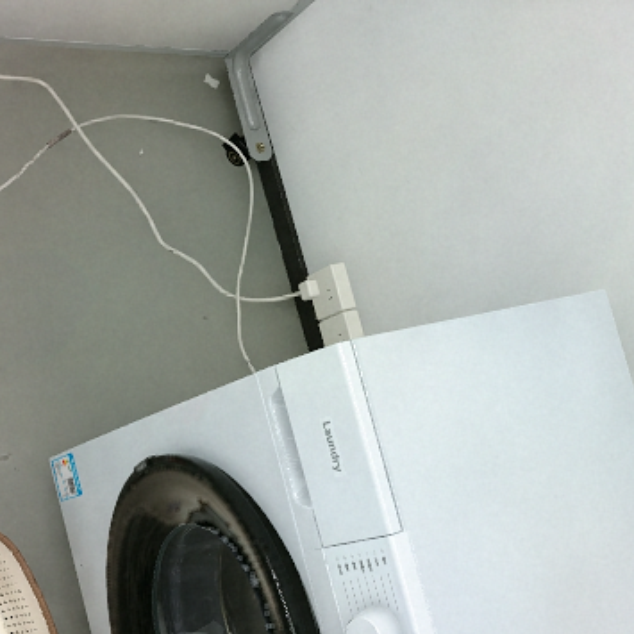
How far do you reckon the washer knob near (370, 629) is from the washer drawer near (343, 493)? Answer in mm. 140mm.
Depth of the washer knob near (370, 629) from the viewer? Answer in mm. 1139mm.
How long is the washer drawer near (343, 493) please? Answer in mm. 200mm.
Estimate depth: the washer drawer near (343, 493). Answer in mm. 1182mm.
